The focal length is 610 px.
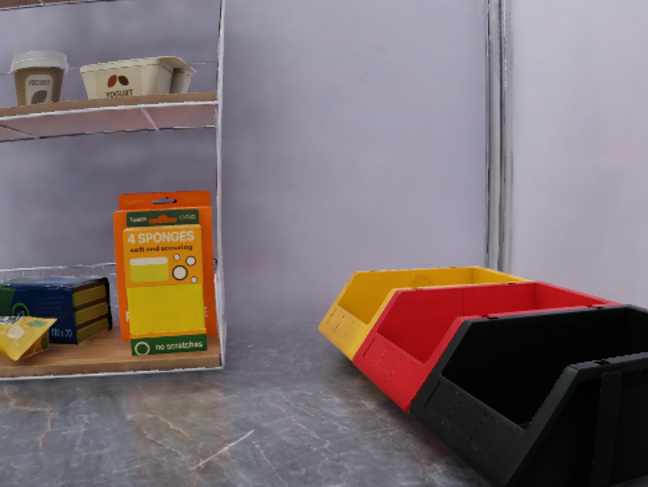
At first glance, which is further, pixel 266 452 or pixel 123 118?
pixel 123 118

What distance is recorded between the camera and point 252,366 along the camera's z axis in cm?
56.2

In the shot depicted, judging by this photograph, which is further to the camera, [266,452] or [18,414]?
[18,414]

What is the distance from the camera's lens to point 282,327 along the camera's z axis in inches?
28.33

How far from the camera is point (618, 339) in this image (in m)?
0.401

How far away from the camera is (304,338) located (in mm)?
666

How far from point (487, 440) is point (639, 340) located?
174 mm

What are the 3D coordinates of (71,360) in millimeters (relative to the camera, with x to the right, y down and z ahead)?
(-239, 105, 537)

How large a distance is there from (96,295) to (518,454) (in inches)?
19.83

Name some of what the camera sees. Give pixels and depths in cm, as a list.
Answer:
- black bin [594, 398]: 27.3 cm
- yogurt cup [28, 70]: 60.9 cm
- red bin [383, 351]: 45.2 cm
- yellow packet [15, 342]: 53.3 cm

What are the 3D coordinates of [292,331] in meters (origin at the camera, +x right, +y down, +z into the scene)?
(-0.036, 0.100, 0.698)

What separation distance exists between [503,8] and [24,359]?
769mm

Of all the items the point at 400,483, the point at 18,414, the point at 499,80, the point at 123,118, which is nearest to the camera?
the point at 400,483

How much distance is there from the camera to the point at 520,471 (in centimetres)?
26.1

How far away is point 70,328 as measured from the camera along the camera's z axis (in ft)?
1.949

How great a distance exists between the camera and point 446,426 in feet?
1.077

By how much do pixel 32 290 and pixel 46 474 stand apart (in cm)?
31.6

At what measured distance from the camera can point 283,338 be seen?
2.190 feet
